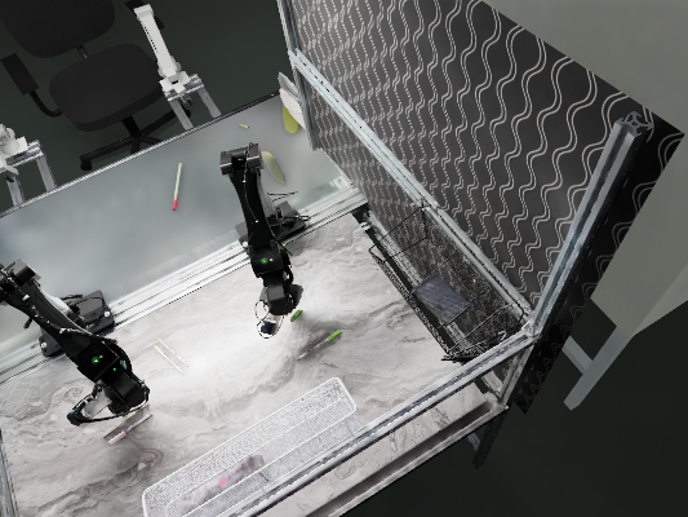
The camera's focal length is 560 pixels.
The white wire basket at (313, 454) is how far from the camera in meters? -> Estimated at 1.01 m.
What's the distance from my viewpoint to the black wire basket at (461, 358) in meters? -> Estimated at 1.10 m.
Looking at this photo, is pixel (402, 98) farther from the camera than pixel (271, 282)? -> No.
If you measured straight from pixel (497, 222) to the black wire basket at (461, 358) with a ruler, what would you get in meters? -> Close to 0.28 m.
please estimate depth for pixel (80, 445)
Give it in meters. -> I'd estimate 1.44 m.
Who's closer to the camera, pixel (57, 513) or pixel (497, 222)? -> Pixel (497, 222).
